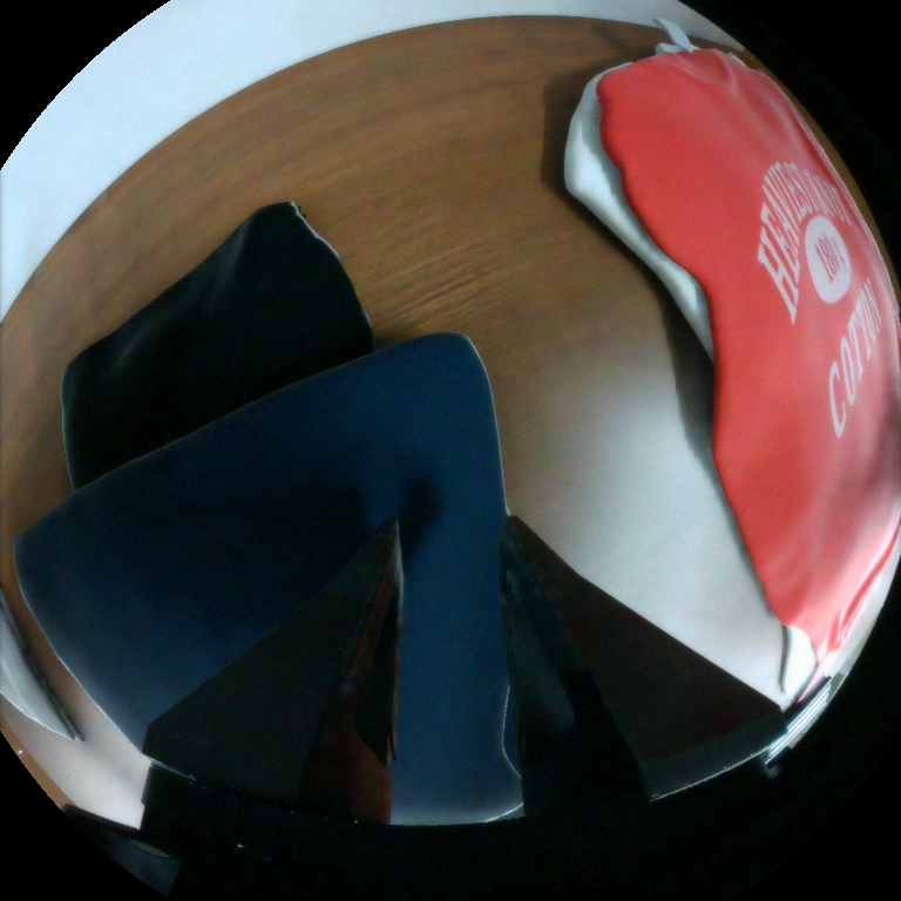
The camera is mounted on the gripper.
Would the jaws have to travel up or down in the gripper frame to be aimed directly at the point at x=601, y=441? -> down
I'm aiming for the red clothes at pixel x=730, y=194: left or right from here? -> right
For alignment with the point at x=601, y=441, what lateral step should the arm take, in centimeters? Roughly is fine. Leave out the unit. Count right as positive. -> +8
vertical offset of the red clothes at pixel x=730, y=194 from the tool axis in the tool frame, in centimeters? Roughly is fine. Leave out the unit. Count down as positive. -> -13
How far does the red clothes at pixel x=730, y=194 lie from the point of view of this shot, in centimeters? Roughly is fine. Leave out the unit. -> 13
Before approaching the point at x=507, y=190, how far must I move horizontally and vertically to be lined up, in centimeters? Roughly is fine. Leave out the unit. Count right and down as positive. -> (+3, -11)
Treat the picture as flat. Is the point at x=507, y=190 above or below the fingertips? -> above
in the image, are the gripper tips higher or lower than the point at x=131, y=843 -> higher
